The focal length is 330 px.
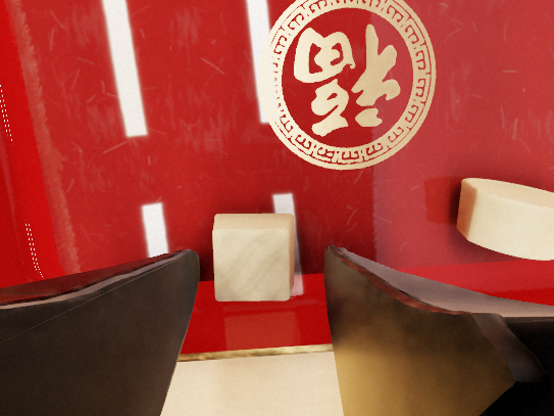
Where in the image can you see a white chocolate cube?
(252,248)

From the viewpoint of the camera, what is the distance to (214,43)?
0.102 m

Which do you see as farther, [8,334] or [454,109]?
[454,109]

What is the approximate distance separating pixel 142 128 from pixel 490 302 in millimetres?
103

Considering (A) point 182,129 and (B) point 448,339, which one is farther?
(A) point 182,129

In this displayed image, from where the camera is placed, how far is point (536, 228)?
87 mm

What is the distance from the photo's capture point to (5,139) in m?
0.107

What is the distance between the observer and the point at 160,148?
4.25 inches

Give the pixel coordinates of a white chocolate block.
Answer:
(539,221)

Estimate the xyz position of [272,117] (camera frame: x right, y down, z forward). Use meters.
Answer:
(-0.001, -0.029, 0.106)

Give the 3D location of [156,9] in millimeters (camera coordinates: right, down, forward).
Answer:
(-36, -60, 101)

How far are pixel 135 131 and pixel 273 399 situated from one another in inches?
4.35

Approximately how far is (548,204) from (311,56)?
8.1 cm

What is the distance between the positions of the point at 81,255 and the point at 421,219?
11.7cm

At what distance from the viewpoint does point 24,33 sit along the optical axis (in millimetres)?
102

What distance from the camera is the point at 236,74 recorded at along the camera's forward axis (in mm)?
104

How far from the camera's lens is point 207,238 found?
113 millimetres

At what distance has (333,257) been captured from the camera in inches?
3.51
